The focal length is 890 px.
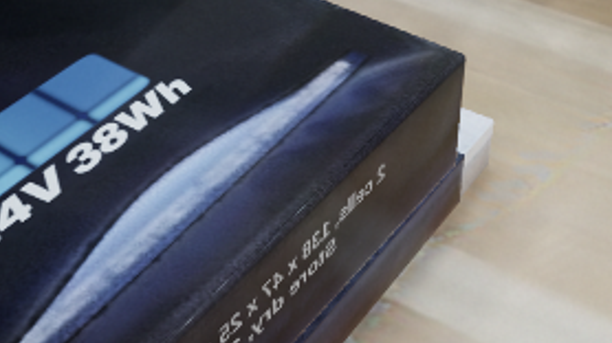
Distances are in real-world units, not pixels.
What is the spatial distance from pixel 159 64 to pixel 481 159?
0.344ft

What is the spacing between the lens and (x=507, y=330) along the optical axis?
0.782ft

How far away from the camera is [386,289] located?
0.249 m

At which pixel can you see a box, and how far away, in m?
(368,286), 0.237 m

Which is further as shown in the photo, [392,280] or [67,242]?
[392,280]

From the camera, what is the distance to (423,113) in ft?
0.729

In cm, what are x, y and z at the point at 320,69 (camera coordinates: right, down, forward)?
(0.4, -2.6, 22.8)

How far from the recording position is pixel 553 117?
0.990ft

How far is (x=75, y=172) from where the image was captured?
20.4 centimetres

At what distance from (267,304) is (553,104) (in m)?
0.156

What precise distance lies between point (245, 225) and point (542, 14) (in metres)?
0.203

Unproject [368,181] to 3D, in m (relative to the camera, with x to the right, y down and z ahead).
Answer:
(0.015, 0.002, 0.212)

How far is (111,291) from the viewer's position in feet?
0.585

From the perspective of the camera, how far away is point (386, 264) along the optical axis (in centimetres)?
24.2

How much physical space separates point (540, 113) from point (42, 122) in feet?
0.550

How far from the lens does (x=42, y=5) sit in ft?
0.837
